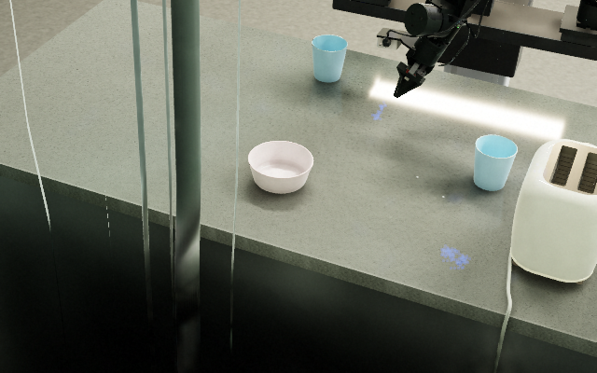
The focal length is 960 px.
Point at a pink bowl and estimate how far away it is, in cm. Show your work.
Pixel: (268, 172)
Opposite edges: (249, 167), (311, 167)
Span in the image = 311 - 249 = 62 px
Real span ≈ 12.0 cm
Distance = focal length * real span / span in the image = 960 * 12.0 / 62 = 185.8 cm
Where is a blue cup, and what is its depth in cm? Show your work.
Pixel: (495, 155)
Opposite edges: (494, 190), (496, 135)
Span in the image = sqrt((496 - 494)^2 + (190 - 135)^2) = 55 px
Real span ≈ 10.7 cm
Distance = focal length * real span / span in the image = 960 * 10.7 / 55 = 186.8 cm
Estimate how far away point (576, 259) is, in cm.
157.1
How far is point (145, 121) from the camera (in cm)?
195.2
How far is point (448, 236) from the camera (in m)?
1.702
